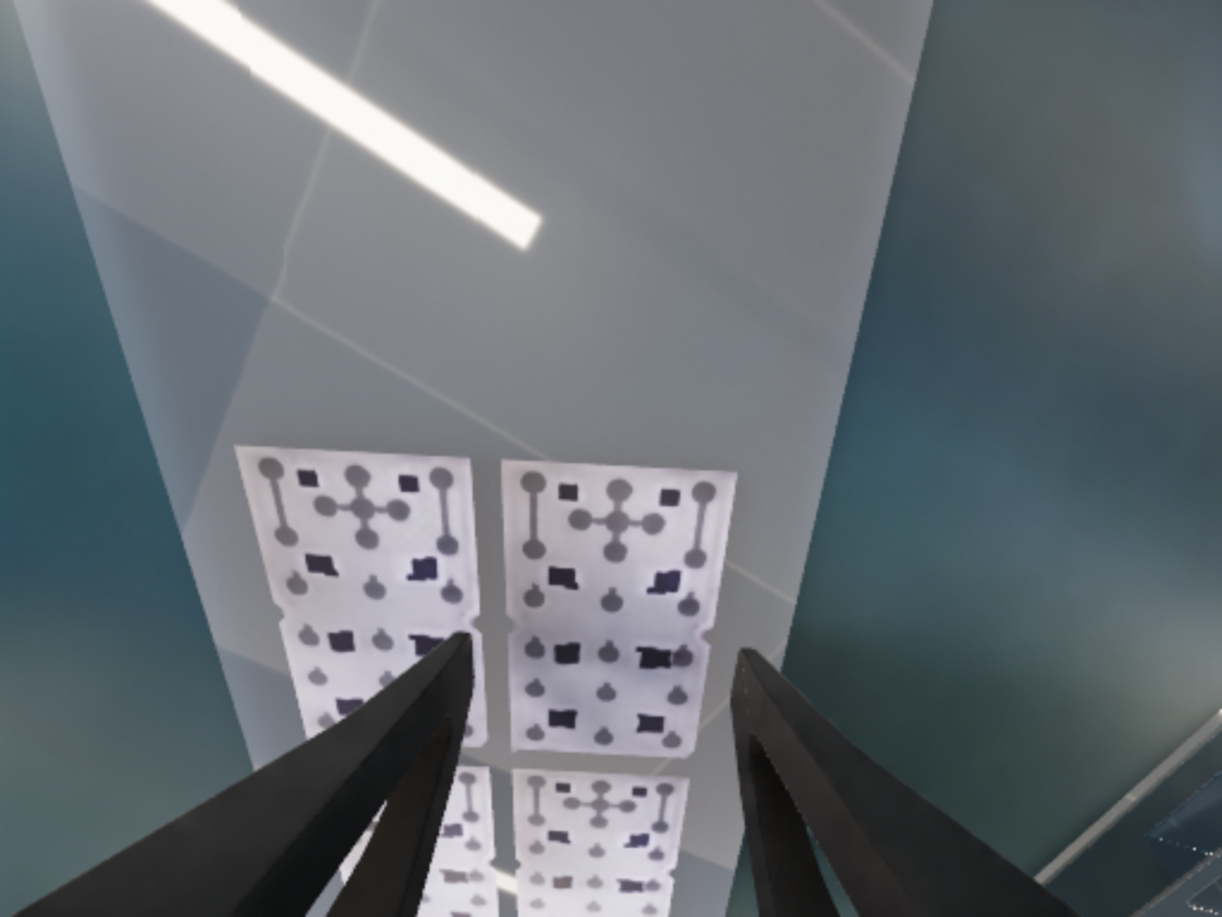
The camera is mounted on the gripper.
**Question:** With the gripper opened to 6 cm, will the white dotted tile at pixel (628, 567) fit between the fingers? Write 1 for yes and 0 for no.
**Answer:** 1

